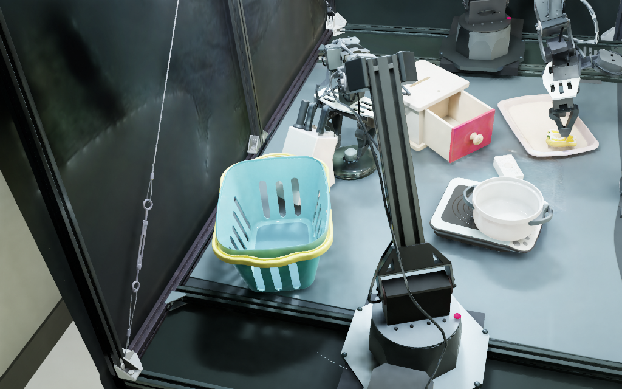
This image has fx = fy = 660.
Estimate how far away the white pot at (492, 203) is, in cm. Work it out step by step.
True span ≈ 12.3 cm
Edge pixels: (475, 222), (540, 191)
Apparent span = √((540 - 475)² + (222 - 191)²) = 72 px
Depth = focal length · true span / apparent span = 660 · 12.3 / 72 = 112.8 cm
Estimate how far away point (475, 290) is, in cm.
108.5
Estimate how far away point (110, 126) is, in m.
0.926
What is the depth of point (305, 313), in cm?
106.2
